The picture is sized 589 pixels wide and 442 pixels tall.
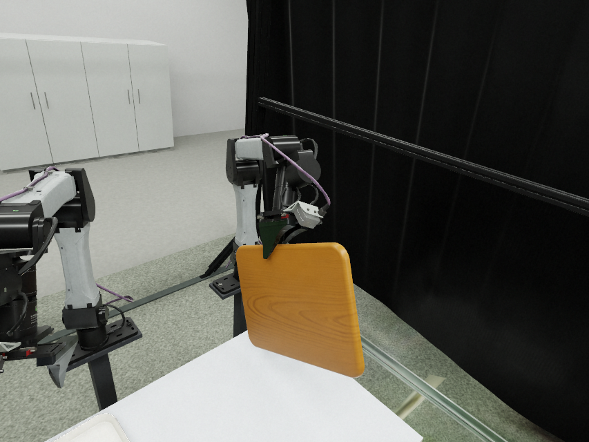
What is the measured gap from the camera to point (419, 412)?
1.609 meters

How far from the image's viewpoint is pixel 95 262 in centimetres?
235.0

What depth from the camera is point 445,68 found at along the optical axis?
1.352 metres

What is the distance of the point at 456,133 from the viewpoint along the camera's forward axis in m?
1.453

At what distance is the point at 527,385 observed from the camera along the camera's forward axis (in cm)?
154.3

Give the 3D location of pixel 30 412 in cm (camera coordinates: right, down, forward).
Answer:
(-103.0, 74.7, 147.2)

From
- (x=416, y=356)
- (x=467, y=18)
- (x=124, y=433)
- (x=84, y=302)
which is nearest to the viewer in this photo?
(x=124, y=433)

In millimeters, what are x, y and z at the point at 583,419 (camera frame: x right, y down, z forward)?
(1116, 766, 1405)

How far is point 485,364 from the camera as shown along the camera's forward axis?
170.5cm

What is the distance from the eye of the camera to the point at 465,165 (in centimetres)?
128.5

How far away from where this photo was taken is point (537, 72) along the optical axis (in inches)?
46.07

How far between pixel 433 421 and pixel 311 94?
164.2 centimetres

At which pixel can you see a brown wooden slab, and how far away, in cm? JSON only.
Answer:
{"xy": [293, 312], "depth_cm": 80.8}

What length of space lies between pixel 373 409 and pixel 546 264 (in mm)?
925

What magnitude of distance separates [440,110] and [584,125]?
47.4cm

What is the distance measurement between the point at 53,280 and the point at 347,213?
1.731 m

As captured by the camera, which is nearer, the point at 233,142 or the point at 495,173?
the point at 233,142

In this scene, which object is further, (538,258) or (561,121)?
(538,258)
